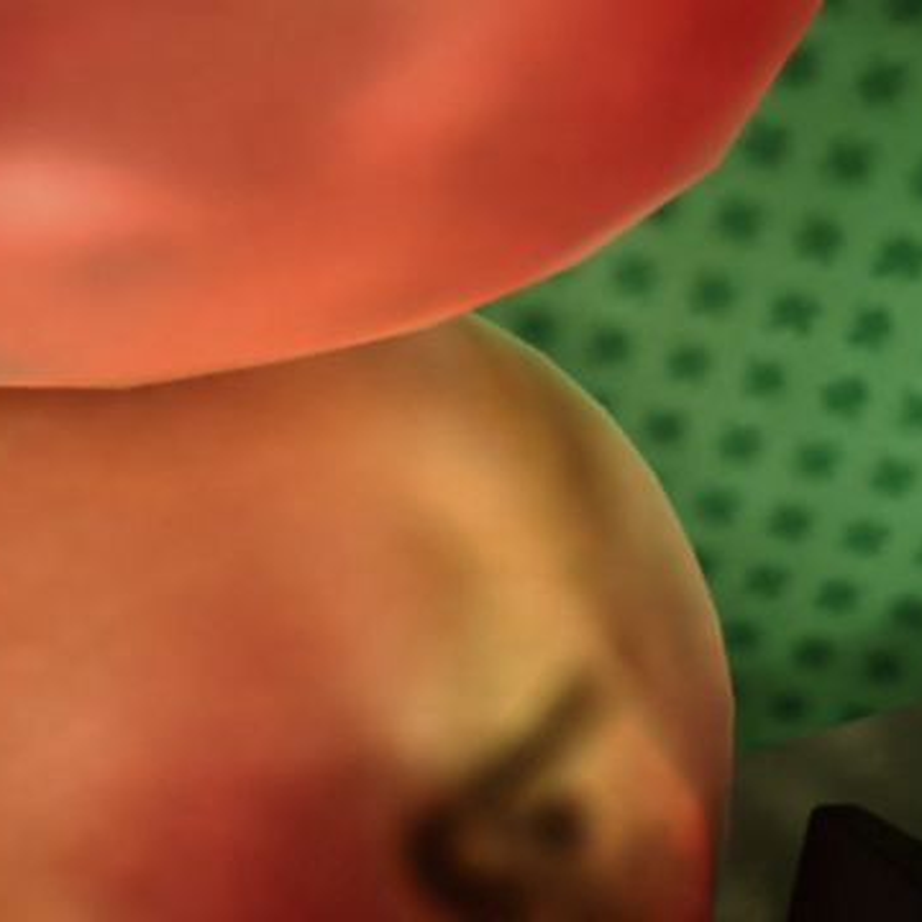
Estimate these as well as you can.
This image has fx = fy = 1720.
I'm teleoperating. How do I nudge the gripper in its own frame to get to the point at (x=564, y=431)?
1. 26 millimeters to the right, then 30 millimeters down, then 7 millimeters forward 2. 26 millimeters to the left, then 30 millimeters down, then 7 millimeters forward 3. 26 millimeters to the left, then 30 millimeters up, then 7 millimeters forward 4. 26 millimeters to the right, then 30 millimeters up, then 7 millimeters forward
4
